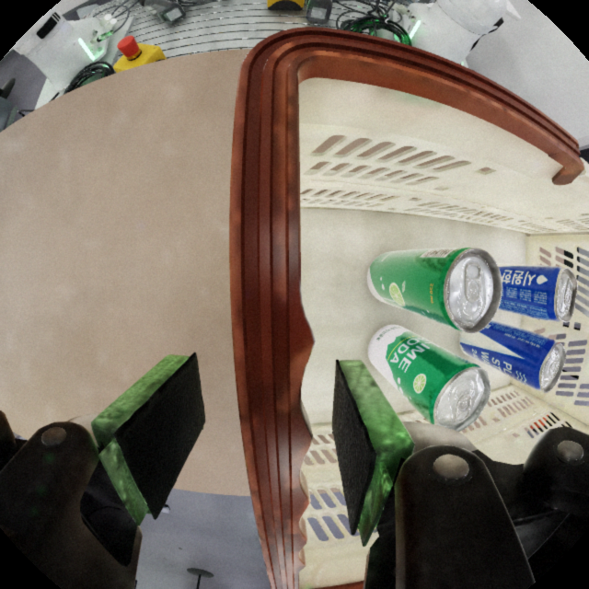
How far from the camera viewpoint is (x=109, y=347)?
0.251m

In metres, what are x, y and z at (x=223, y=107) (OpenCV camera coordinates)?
(-0.080, -0.209, 0.229)

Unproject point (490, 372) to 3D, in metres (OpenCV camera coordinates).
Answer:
(0.283, 0.113, 0.289)

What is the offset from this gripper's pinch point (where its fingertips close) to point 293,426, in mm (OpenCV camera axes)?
(8, 1, -17)

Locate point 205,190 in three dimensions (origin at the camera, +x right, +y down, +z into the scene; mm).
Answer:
(-91, -107, 240)

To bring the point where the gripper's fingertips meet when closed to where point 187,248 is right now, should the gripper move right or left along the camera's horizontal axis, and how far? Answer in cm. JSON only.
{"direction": "left", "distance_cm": 10.1}

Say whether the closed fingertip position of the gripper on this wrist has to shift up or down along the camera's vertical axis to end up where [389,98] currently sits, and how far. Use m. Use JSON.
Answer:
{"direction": "up", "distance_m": 0.089}

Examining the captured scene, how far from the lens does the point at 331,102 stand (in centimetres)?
6.7

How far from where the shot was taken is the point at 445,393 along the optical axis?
13.6 centimetres

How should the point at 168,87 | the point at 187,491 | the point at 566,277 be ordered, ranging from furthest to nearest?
the point at 187,491, the point at 168,87, the point at 566,277

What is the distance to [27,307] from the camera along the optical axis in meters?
0.233

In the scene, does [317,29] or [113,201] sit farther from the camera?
[113,201]

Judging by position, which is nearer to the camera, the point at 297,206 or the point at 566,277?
the point at 297,206

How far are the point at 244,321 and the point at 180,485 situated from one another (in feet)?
1.292

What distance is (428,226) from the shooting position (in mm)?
255

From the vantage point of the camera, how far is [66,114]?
203mm

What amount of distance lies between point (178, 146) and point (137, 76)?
5.93 inches

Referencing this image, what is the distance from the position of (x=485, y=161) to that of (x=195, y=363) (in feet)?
0.487

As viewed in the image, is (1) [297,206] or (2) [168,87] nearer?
(1) [297,206]

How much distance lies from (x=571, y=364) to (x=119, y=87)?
2.265 feet

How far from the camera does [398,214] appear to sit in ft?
0.824

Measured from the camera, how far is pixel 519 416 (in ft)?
0.691

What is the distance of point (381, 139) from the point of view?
0.298ft

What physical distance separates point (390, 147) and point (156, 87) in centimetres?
31.0

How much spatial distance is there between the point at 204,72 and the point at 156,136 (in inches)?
4.04

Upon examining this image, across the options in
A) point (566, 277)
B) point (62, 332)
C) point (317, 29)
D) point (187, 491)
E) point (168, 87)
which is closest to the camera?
point (317, 29)

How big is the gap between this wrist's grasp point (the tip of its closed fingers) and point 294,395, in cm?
2.1
